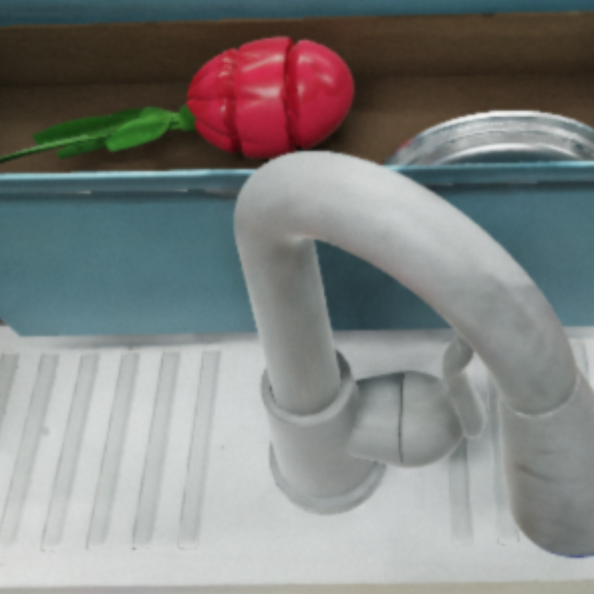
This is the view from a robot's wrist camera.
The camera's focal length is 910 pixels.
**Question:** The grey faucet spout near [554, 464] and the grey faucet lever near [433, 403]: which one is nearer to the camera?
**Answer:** grey faucet spout

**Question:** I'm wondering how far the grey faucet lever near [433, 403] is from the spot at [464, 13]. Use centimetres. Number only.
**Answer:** 14.3

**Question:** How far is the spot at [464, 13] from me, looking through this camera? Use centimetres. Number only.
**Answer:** 31.6

